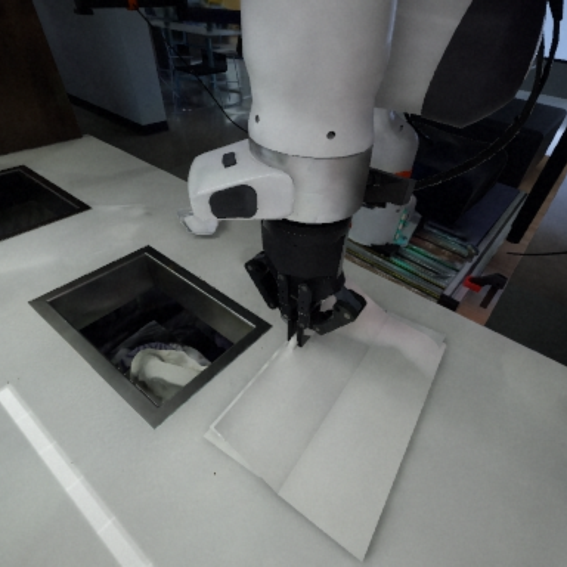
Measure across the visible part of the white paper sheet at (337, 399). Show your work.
True size ~ 17.0 cm
Endpoints: (278, 352), (404, 453)
Size in the image = sqrt((404 - 278)**2 + (453 - 352)**2) = 161 px
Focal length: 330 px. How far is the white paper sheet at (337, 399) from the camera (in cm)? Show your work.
Depth = focal length * true size / size in the image = 330 * 17.0 / 161 = 34.8 cm
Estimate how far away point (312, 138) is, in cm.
19.3
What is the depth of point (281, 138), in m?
0.197
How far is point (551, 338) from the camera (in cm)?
166.8
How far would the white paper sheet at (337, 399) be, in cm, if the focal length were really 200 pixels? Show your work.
Depth = focal length * true size / size in the image = 200 * 17.0 / 161 = 21.1 cm
